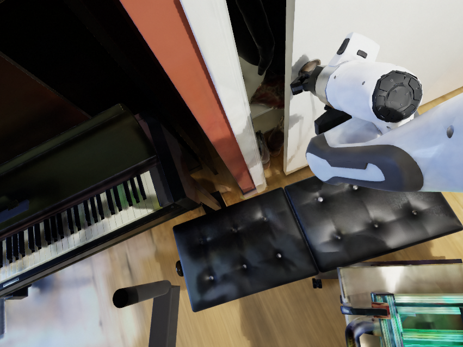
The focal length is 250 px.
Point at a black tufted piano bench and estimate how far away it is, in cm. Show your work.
Pixel: (312, 209)
Endpoints: (299, 180), (327, 271)
Span in the image = √((327 - 299)² + (271 - 180)²) = 95 px
Physical span ≈ 34.8 cm
Distance from the camera = focal length × physical span / span in the image = 250 × 34.8 / 95 = 91.6 cm
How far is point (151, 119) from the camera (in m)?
0.866
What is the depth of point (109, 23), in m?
0.659
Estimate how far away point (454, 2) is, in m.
0.644
